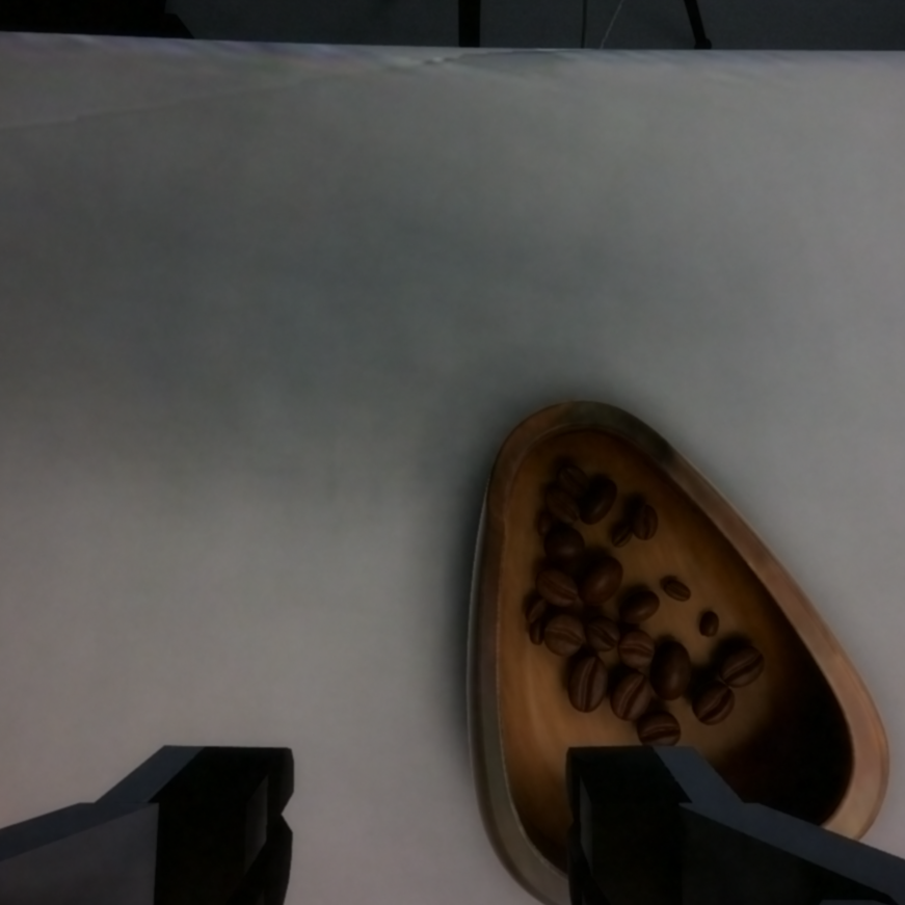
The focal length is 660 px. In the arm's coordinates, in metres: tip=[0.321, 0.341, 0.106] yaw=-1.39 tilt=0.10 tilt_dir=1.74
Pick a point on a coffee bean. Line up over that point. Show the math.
Coffee bean: pixel (741, 657)
Going straight down, the gripper lands at: (469, 690)
Gap right in the image ≈ 0.055 m
Gap up in the image ≈ 0.004 m
Image right, in the arm's axes = (cos(yaw), sin(yaw)) = (cos(-1.39), sin(-1.39)) = (0.180, -0.984)
Image up, in the arm's axes = (-sin(yaw), cos(yaw)) = (0.984, 0.180)
Move = gap right · image right + gap up · image up = 0.055 · (0.180, -0.984) + 0.004 · (0.984, 0.180) = (0.014, -0.053) m
New position = tip + move = (0.321, 0.341) + (0.014, -0.053) = (0.335, 0.288) m
Distance to move = √(0.014² + (-0.053)²) = 0.055 m
Lined up before moving (within 0.02 m)? 0.055 ≥ 0.02, so no
